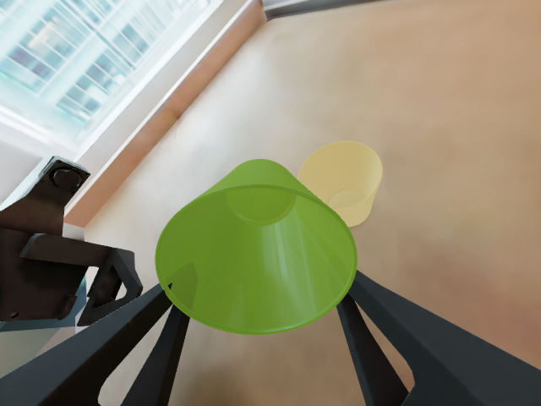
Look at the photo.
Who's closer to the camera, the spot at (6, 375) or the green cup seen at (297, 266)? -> spot at (6, 375)
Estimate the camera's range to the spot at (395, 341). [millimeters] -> 55
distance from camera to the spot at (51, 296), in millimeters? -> 167
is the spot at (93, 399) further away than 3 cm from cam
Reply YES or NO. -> YES
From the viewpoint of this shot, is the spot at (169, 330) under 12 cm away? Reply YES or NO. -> YES
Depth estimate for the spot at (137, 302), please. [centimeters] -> 6.9
